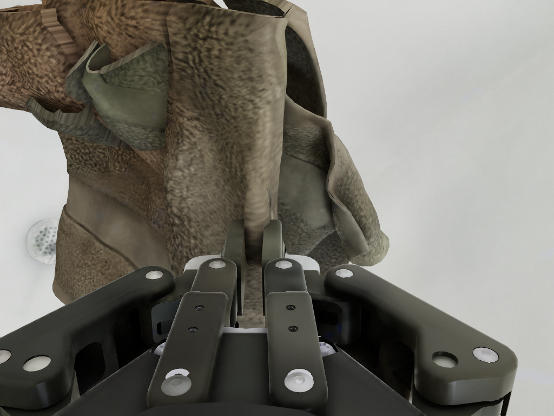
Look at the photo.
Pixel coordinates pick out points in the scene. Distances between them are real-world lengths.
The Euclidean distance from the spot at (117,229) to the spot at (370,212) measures 18.9 cm.
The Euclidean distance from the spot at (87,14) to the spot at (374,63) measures 88.7 cm.
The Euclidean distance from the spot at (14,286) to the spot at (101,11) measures 106.6 cm.
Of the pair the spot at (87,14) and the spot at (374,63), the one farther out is the spot at (374,63).
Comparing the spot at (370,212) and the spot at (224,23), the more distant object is the spot at (370,212).
